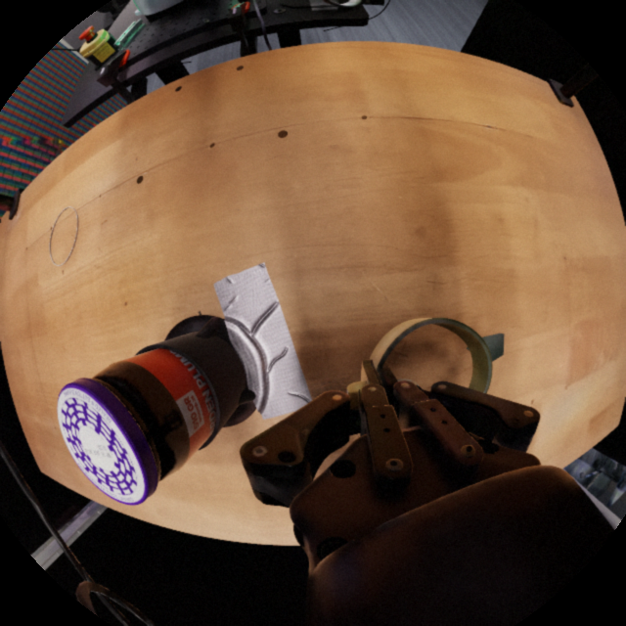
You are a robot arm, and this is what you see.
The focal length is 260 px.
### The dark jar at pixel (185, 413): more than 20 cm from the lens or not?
No.

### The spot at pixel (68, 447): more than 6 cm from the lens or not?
Yes.

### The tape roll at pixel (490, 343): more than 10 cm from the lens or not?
Yes.

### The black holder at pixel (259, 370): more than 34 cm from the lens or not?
No.

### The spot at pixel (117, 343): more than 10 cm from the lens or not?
Yes.

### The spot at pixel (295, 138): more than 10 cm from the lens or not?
Yes.

